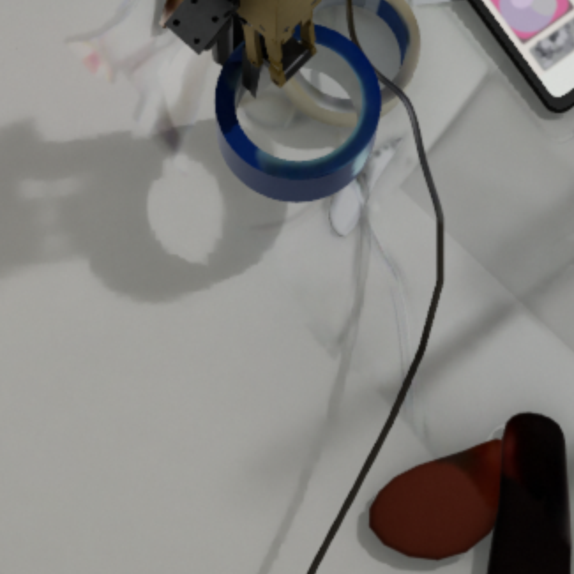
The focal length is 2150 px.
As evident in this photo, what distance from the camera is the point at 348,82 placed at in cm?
136.1

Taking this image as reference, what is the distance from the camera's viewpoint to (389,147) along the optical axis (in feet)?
4.81

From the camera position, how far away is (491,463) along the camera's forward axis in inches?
56.00

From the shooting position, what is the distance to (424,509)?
141.6 cm
